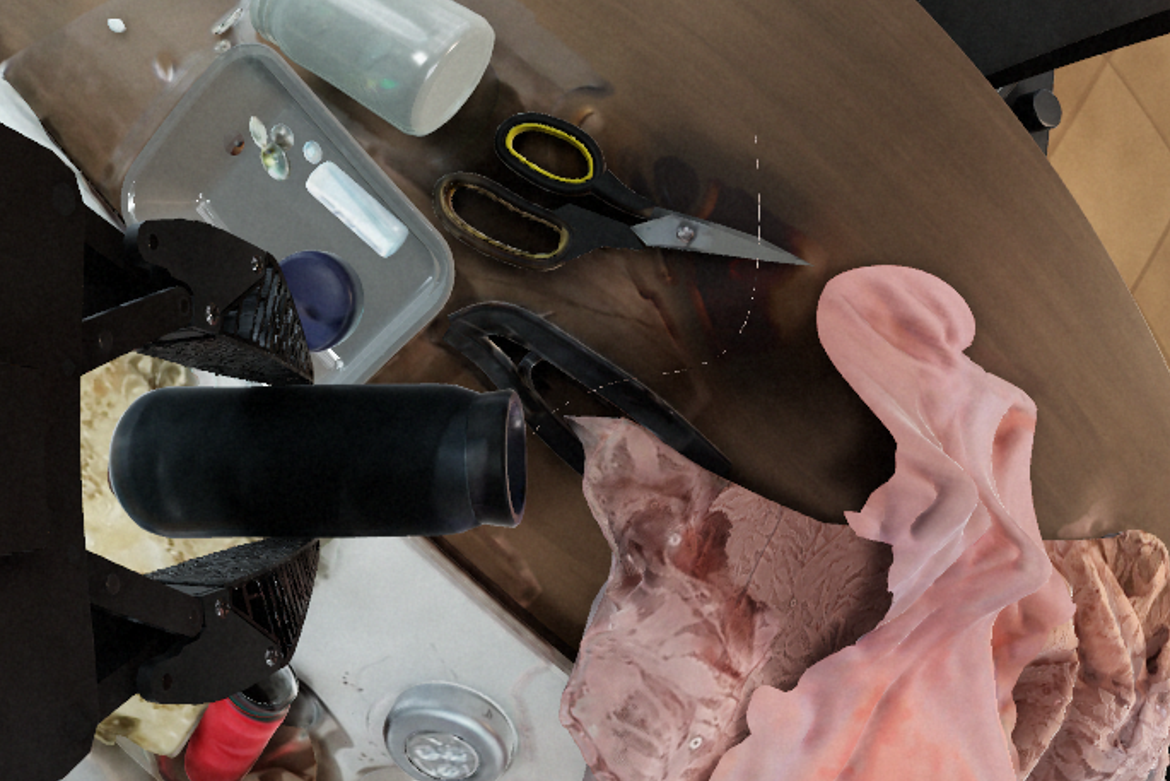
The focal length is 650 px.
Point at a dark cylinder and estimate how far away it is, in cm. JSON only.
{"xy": [229, 489], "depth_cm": 16.2}
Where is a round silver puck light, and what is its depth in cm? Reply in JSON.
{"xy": [446, 722], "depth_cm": 31.0}
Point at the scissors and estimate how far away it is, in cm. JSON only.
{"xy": [595, 234], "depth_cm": 31.1}
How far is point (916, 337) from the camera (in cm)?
31.1
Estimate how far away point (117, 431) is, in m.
0.168
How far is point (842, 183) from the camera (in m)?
0.303
